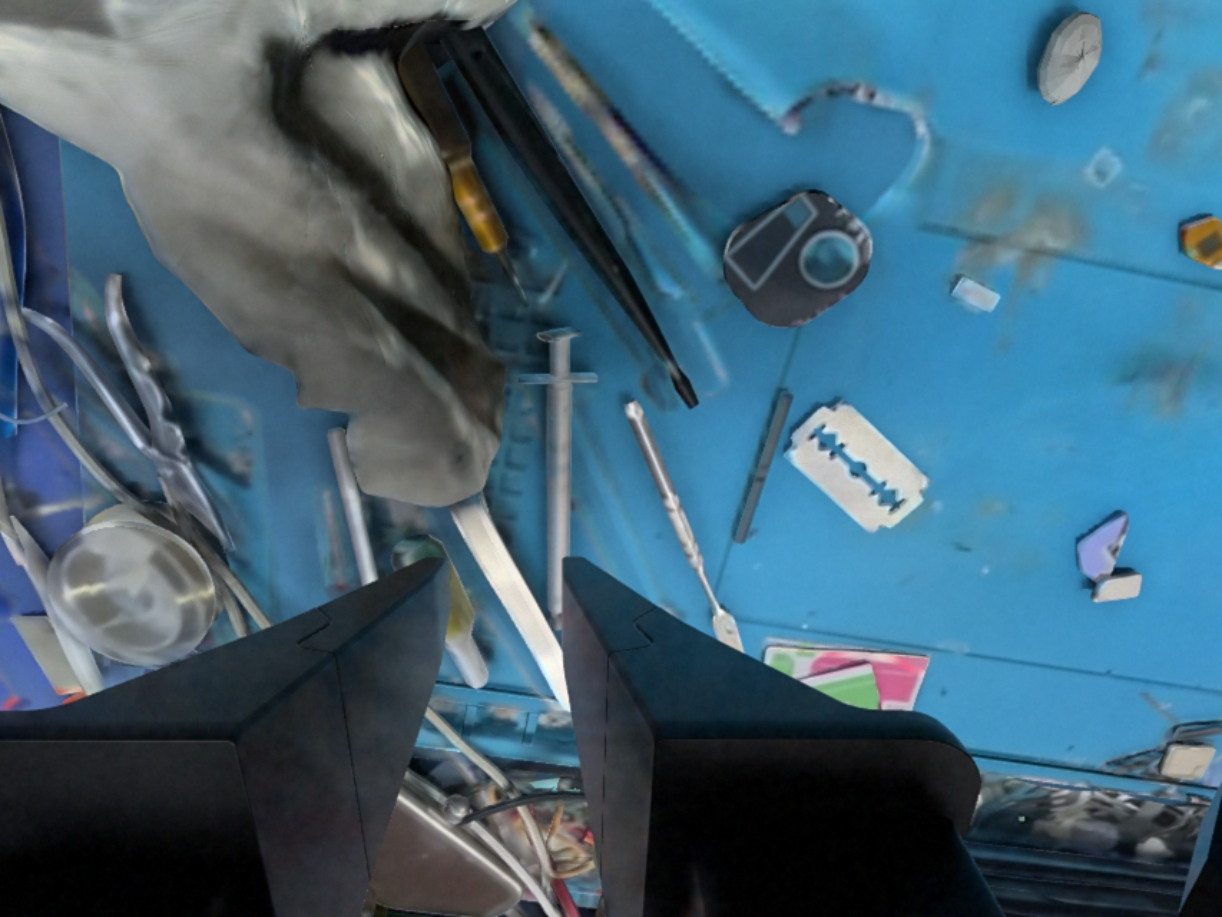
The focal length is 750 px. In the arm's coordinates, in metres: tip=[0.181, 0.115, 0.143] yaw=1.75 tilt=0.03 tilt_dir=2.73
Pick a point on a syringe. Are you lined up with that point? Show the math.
Syringe: pixel (559, 486)
Going straight down, the gripper lands at: (518, 436)
Offset right in the picture ≈ 0.011 m
Offset up in the picture ≈ -0.011 m
Picture right, in the arm's axes = (cos(yaw), sin(yaw)) = (cos(1.75), sin(1.75)) = (-0.178, 0.984)
Picture up, in the arm's axes = (-sin(yaw), cos(yaw)) = (-0.984, -0.178)
Move = offset right × picture right + offset up × picture up = 0.011 × (-0.178, 0.984) + (-0.011) × (-0.984, -0.178) = (0.009, 0.013) m
Target = tip + move = (0.181, 0.115) + (0.009, 0.013) = (0.190, 0.128) m
Distance to move = √(0.009² + 0.013²) = 0.016 m
Lined up (within 0.02 m)? 0.016 < 0.02, so yes
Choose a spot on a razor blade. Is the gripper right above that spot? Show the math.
Razor blade: pixel (855, 433)
Going straight down, the gripper lands at: (518, 436)
Offset right in the picture ≈ 0.091 m
Offset up in the picture ≈ 0.002 m
Picture right, in the arm's axes = (cos(yaw), sin(yaw)) = (cos(1.75), sin(1.75)) = (-0.178, 0.984)
Picture up, in the arm's axes = (-sin(yaw), cos(yaw)) = (-0.984, -0.178)
Move = offset right × picture right + offset up × picture up = 0.091 × (-0.178, 0.984) + 0.002 × (-0.984, -0.178) = (-0.018, 0.089) m
Target = tip + move = (0.181, 0.115) + (-0.018, 0.089) = (0.163, 0.204) m
Distance to move = √((-0.018)² + 0.089²) = 0.091 m
Lined up (within 0.02 m)? 0.091 ≥ 0.02, so no
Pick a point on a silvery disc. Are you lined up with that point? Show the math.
Silvery disc: pixel (119, 613)
Going straight down, the gripper lands at: (518, 436)
Offset right in the picture ≈ -0.110 m
Offset up in the picture ≈ -0.046 m
Picture right, in the arm's axes = (cos(yaw), sin(yaw)) = (cos(1.75), sin(1.75)) = (-0.178, 0.984)
Picture up, in the arm's axes = (-sin(yaw), cos(yaw)) = (-0.984, -0.178)
Move = offset right × picture right + offset up × picture up = -0.110 × (-0.178, 0.984) + (-0.046) × (-0.984, -0.178) = (0.065, -0.100) m
Target = tip + move = (0.181, 0.115) + (0.065, -0.100) = (0.246, 0.015) m
Distance to move = √(0.065² + (-0.100)²) = 0.119 m
Lined up (within 0.02 m)? 0.119 ≥ 0.02, so no
